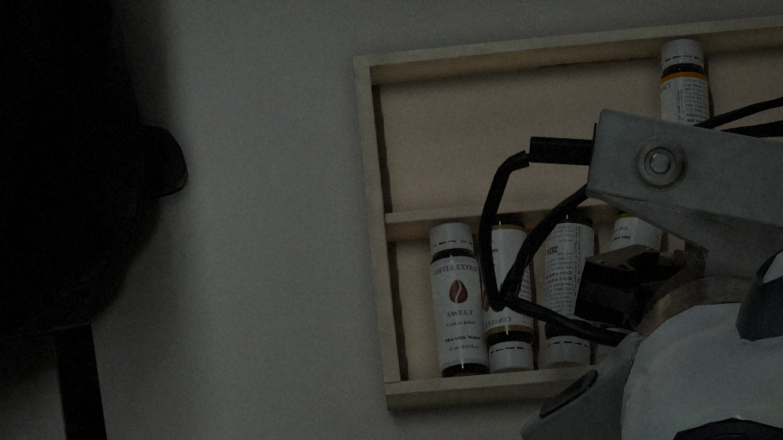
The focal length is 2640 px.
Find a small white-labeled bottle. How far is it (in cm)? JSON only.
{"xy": [453, 344], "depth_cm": 127.8}
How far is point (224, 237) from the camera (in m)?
1.327
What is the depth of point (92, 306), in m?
1.315
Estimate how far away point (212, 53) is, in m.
1.364
